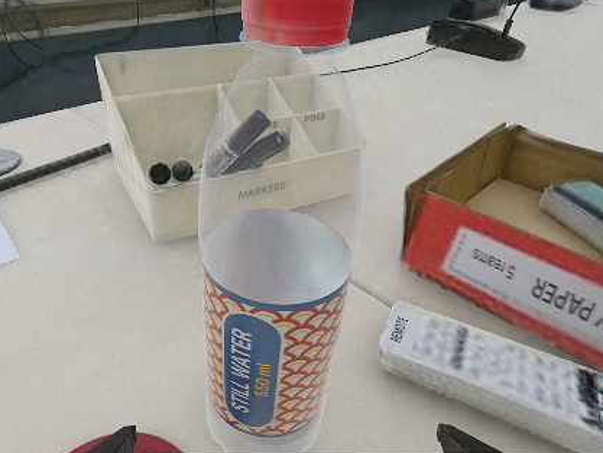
How distant is the green whiteboard eraser at column 589, row 217 from the spot at pixel column 493, row 230?
Answer:
The direct distance between the spot at pixel column 493, row 230 and the green whiteboard eraser at column 589, row 217 works out to 15.9 centimeters.
How far does the camera sit from the green whiteboard eraser at column 589, row 217?
Answer:
The distance between the lens and the green whiteboard eraser at column 589, row 217 is 42.4 centimeters.
How far does the camera sit from the clear water bottle at column 291, row 197?
Answer:
The estimated depth of the clear water bottle at column 291, row 197 from the camera is 13.5 centimeters.
Is the spot at pixel column 493, row 230 further back in the scene than the white remote control at column 560, row 388? Write 1 for yes and 0 for no.
Answer:
1
Measure how far the spot at pixel column 493, row 149 and the white remote control at column 560, row 388 are from each other.
Answer:
The distance from the spot at pixel column 493, row 149 to the white remote control at column 560, row 388 is 26.6 centimeters.
Tell me the distance between the camera and the spot at pixel column 171, row 201.
Answer:
The distance from the camera to the spot at pixel column 171, row 201 is 34.9 centimeters.
Could you estimate how far the spot at pixel column 493, row 149 is from the camera?
Answer:
The distance between the lens and the spot at pixel column 493, row 149 is 46.9 centimeters.
